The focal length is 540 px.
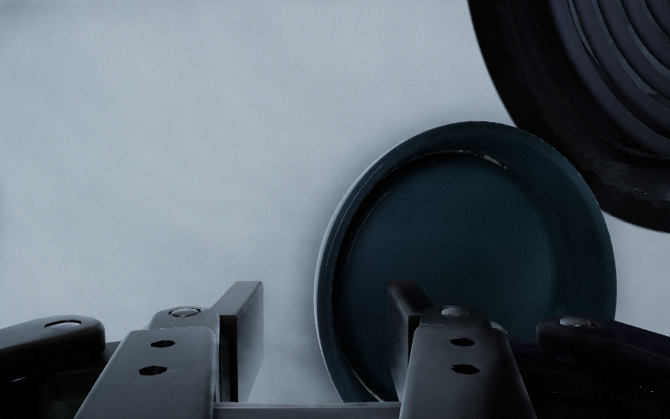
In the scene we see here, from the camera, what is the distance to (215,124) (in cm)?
19.4

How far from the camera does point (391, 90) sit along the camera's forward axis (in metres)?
0.212

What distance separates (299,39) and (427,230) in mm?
88

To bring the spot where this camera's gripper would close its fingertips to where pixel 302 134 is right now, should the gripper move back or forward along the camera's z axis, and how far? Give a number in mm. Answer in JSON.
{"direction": "forward", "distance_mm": 63}

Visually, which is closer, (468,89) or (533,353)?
(533,353)

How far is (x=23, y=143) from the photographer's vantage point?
0.580 feet

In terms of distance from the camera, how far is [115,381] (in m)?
0.053

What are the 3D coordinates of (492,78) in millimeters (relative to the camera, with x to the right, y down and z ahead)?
(65, -54, 225)

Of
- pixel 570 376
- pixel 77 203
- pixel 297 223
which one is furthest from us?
pixel 297 223

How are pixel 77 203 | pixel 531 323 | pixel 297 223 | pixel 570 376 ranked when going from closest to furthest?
pixel 570 376 < pixel 77 203 < pixel 297 223 < pixel 531 323

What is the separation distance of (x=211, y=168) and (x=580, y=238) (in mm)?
153

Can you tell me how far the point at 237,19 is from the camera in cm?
19.4

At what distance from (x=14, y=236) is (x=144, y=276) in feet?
0.140

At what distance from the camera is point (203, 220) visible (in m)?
0.195

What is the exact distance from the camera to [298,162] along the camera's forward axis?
0.204 meters

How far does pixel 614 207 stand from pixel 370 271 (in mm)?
121

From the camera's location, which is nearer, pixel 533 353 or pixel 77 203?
pixel 533 353

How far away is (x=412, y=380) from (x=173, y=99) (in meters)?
0.160

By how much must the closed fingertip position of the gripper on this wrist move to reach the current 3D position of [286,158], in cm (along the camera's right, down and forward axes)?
(-1.5, -4.7, 6.2)

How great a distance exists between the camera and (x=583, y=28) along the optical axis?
233 millimetres

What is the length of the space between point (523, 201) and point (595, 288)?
1.84 inches

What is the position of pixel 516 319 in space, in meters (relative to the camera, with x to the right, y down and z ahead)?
(0.077, 0.046, 0.230)

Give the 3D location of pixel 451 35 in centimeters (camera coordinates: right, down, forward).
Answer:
(4.7, -7.0, 21.8)

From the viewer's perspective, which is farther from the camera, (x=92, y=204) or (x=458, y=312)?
(x=92, y=204)

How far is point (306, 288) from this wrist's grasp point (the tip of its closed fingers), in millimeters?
67

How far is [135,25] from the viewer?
0.606 ft

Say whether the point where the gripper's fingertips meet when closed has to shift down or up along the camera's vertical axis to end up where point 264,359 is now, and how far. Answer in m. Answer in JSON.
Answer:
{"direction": "down", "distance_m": 0.028}
